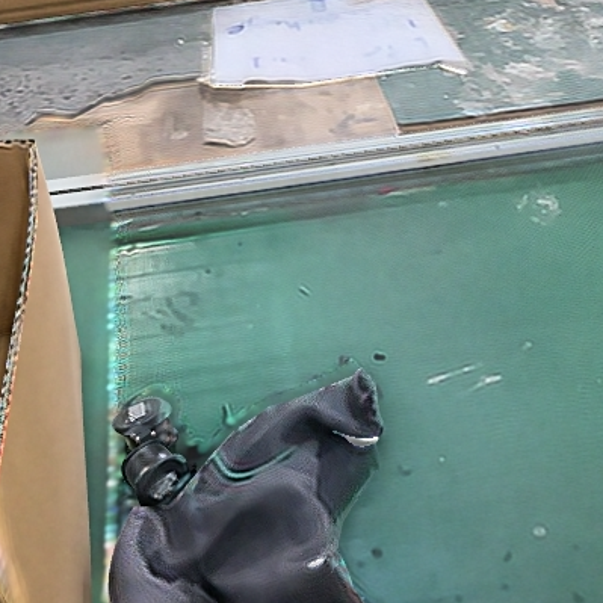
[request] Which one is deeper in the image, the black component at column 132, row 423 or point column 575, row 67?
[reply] Point column 575, row 67.
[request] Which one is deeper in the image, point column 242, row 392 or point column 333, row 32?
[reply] Point column 333, row 32.
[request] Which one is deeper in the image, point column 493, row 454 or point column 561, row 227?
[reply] Point column 561, row 227.
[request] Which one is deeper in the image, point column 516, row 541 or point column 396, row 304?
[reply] Point column 396, row 304.
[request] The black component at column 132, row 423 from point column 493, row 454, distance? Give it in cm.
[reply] Approx. 21.8 centimetres.
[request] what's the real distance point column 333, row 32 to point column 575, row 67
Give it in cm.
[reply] Approx. 24.4 centimetres.
